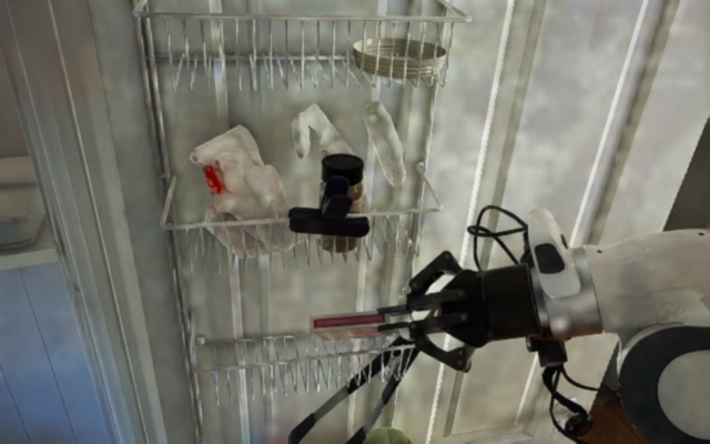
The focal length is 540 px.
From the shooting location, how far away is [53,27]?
54.8 cm

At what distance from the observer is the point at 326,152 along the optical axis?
0.58m

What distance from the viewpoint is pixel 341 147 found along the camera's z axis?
1.959 feet

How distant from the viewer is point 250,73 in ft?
1.91

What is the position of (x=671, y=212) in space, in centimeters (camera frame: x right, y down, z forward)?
(105.2, -3.1, 179.1)

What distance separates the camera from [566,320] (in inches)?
20.15

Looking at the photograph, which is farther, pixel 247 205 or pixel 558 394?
pixel 558 394

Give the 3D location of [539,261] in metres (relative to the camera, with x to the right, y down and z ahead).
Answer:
(0.173, 0.037, 0.506)

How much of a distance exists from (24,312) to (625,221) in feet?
3.46

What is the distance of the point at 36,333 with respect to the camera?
3.406ft

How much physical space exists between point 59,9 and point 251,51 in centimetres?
19.7

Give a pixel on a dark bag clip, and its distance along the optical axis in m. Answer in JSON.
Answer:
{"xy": [334, 198], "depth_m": 0.509}

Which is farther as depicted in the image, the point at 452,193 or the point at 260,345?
the point at 260,345

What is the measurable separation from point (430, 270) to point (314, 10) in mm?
304

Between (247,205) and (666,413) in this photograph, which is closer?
(666,413)

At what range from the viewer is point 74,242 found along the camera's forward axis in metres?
0.67

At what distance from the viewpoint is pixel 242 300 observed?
0.73 meters

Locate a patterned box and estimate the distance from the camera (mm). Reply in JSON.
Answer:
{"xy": [344, 330], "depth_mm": 622}

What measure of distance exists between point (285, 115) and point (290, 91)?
2.8cm
